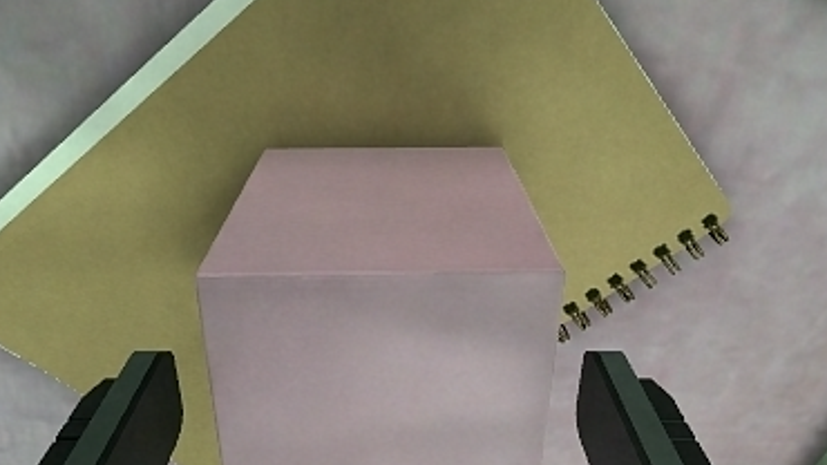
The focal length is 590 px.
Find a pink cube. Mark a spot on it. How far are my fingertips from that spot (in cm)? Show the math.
Where the fingertips would meet: pixel (379, 365), depth ~ 13.2 cm
Pink cube: pixel (412, 278), depth ~ 10.9 cm
Ahead = object depth - fingertip depth = 10.9 - 13.2 = -2.3 cm
Right of the fingertips ~ 0.7 cm
Down from the fingertips ~ -2.4 cm
Distance = sqrt(ahead**2 + right**2 + down**2) = sqrt((-2.3)**2 + 0.7**2 + (-2.4)**2) = 3.4 cm
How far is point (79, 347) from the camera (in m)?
0.195
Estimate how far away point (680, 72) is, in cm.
17.5
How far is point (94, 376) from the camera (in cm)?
20.1
